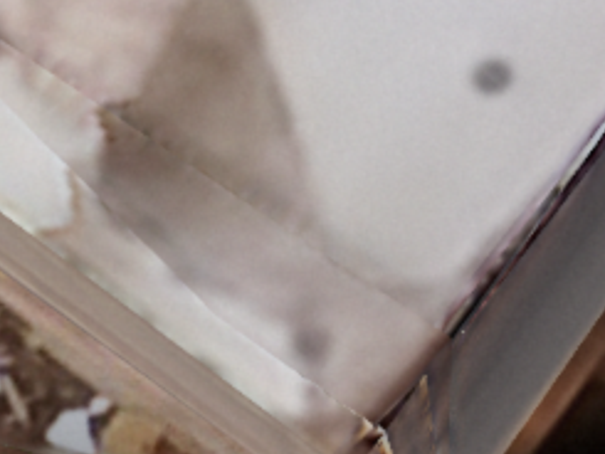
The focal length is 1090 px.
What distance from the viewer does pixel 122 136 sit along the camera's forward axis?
0.15m

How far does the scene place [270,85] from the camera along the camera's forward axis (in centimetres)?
15.4

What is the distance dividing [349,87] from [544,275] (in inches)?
1.98

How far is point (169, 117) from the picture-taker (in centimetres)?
15.5

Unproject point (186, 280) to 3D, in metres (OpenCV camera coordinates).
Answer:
(-0.015, 0.007, 0.147)

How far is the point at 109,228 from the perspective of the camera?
0.15 m

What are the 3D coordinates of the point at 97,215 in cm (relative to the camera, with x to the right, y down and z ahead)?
(-2.7, -0.1, 15.1)

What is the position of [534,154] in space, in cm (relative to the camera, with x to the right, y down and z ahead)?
(3.1, -1.0, 14.6)

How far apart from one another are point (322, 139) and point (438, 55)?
20 mm

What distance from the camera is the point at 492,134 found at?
148mm

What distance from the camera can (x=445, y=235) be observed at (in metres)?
0.14

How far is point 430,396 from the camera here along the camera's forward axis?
0.495ft

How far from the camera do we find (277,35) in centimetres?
15.7

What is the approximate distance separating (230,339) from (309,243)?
0.054ft

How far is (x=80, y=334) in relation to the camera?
491 mm
